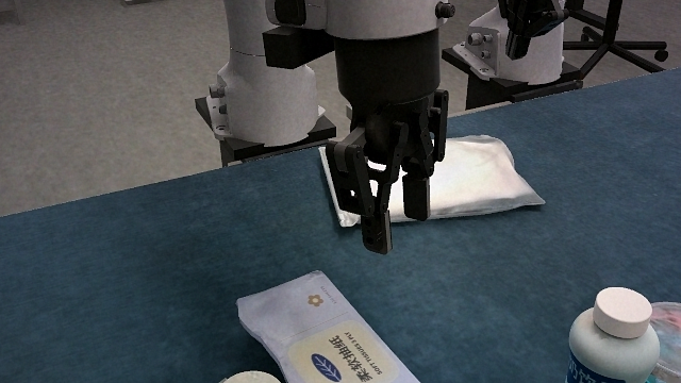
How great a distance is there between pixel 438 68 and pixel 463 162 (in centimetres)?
47.4

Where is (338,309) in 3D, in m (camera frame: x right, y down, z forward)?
(-0.002, 0.114, 0.697)

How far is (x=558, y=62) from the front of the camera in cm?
129.1

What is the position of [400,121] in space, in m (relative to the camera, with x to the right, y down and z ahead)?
(0.044, -0.052, 0.531)

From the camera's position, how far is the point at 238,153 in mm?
1080

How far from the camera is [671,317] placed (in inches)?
27.19

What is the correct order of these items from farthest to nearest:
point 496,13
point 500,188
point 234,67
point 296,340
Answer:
1. point 496,13
2. point 234,67
3. point 500,188
4. point 296,340

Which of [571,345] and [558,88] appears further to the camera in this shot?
[558,88]

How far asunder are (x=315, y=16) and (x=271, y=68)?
557 millimetres

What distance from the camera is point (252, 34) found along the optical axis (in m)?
1.016

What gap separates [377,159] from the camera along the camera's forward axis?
1.738 ft

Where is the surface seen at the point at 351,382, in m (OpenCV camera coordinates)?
(0.010, 0.164, 0.618)

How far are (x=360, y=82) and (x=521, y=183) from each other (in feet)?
1.737

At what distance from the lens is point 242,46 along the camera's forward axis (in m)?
1.034

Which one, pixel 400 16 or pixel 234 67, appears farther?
pixel 234 67

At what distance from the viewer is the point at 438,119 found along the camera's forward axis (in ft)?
1.903

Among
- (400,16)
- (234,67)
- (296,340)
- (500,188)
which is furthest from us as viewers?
(234,67)

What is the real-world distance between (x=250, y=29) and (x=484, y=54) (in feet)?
1.599

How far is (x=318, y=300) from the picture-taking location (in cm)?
70.8

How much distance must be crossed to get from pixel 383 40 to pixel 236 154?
0.631m

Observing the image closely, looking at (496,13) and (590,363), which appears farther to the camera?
(496,13)

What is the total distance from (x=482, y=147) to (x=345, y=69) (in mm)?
542

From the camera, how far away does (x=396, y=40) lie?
0.477m
